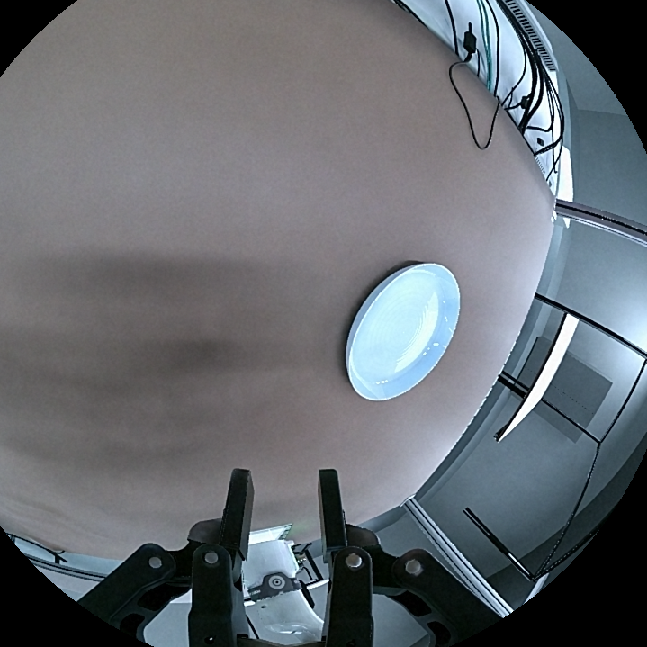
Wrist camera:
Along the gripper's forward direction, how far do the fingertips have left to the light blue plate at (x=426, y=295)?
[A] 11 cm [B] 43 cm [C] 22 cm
[C] 22 cm
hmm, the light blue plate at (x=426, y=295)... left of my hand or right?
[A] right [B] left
[A] right
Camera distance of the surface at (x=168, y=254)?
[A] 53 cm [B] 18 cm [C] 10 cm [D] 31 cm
[B] 18 cm
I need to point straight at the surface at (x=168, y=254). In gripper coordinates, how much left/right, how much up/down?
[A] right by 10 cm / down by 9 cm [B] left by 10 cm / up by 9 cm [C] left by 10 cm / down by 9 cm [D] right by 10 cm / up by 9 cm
[B] left by 10 cm / up by 9 cm
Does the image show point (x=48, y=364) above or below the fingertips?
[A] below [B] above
[B] above
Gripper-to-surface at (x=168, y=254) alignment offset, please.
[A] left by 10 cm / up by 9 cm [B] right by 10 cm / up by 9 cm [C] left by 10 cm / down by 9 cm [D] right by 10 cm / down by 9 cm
[A] left by 10 cm / up by 9 cm
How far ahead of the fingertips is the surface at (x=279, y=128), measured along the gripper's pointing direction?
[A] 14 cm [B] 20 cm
[A] 14 cm
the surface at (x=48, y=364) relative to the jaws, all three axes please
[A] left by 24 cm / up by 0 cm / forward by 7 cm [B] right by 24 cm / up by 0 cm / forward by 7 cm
[A] left by 24 cm / up by 0 cm / forward by 7 cm
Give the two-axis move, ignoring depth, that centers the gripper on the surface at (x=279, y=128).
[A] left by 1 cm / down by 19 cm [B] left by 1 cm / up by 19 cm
[B] left by 1 cm / up by 19 cm
